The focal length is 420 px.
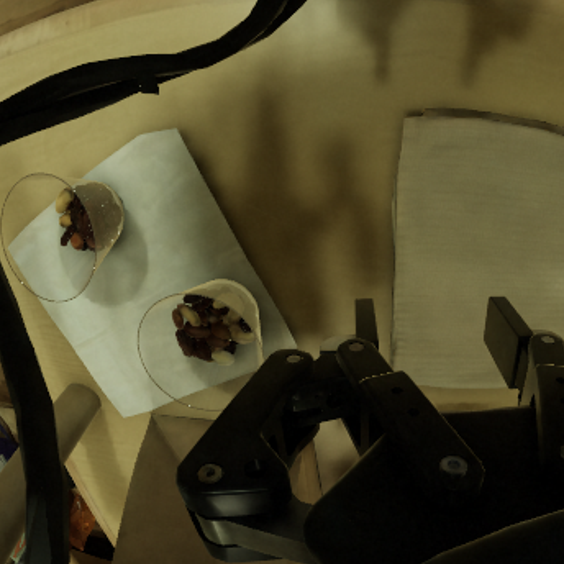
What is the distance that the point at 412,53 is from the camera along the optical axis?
0.245 metres

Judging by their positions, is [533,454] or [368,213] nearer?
[533,454]

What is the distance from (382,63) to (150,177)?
0.595ft

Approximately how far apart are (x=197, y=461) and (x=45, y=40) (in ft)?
1.159

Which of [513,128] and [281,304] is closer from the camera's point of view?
[513,128]

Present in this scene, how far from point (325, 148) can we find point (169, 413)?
277 millimetres

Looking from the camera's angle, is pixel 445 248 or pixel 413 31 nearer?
pixel 413 31

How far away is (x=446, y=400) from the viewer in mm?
337

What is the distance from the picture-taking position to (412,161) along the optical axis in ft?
0.871

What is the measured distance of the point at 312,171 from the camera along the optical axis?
28.6 centimetres

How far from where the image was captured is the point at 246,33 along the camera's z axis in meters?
0.080

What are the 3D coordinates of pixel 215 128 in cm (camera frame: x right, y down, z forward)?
(-5.0, -10.7, 28.5)

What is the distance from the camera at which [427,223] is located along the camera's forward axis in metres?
0.277

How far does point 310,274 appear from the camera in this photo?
31.3cm

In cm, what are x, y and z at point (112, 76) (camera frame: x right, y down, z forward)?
(-3.8, -4.3, 7.9)

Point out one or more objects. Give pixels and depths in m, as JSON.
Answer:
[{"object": "brown cardboard tube", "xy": [0, 530], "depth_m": 0.229}]

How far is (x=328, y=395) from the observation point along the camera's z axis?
0.124 meters

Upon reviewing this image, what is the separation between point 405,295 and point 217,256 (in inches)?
5.58
